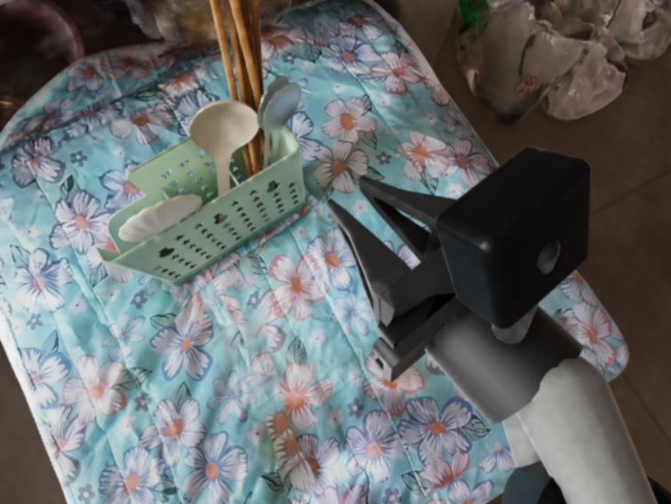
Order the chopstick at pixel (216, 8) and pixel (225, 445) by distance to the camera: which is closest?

chopstick at pixel (216, 8)

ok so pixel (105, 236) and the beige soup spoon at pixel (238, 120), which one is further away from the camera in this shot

pixel (105, 236)

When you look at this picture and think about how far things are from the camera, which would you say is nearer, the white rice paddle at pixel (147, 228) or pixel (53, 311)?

white rice paddle at pixel (147, 228)

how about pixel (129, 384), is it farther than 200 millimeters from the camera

Yep

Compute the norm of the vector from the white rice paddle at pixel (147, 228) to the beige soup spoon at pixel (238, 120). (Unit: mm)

123

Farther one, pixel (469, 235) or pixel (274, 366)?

pixel (274, 366)

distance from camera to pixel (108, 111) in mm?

478

